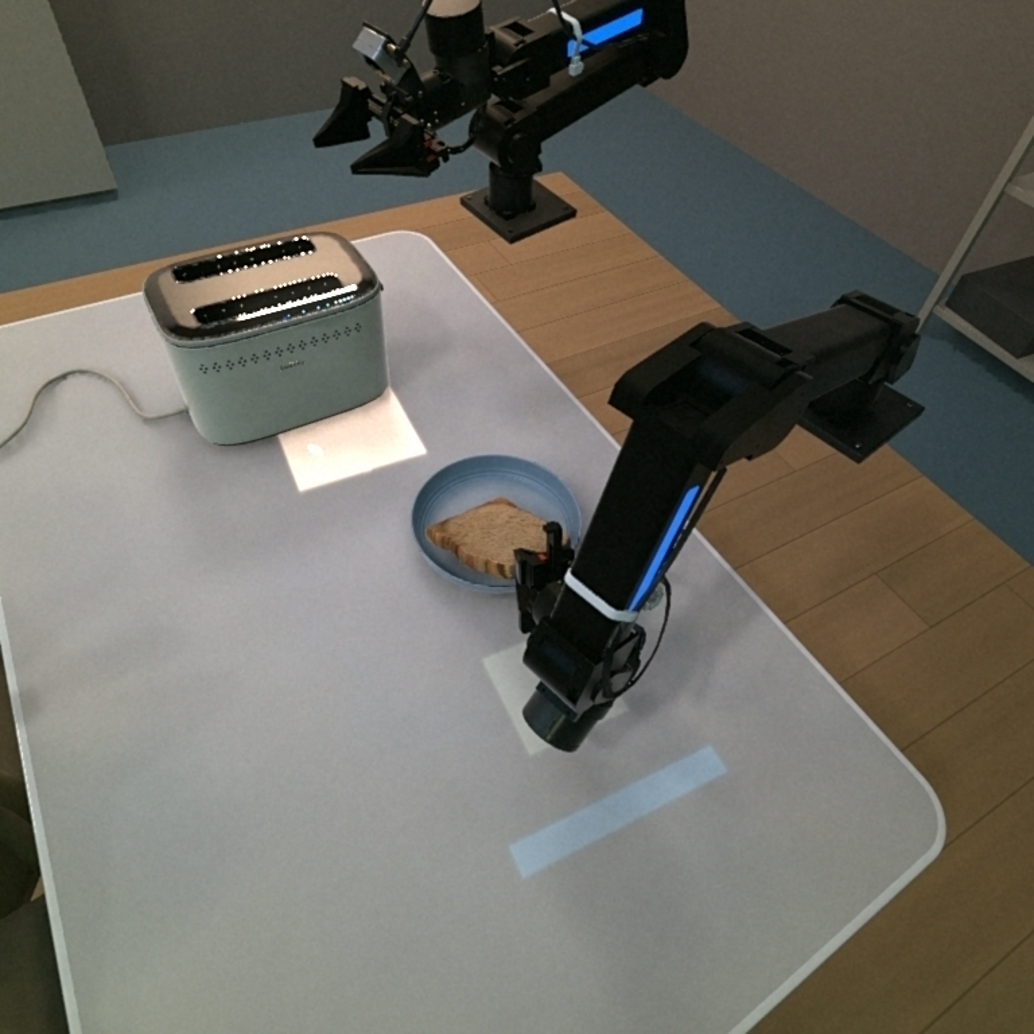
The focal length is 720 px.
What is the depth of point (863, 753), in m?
0.76
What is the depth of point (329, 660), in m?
0.79
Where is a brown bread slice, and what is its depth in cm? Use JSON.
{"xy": [471, 536], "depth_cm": 82.7}
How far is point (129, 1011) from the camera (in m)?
0.58
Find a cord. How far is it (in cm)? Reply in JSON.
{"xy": [4, 439], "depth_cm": 94.1}
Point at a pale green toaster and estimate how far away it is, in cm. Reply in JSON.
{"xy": [243, 327], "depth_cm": 85.4}
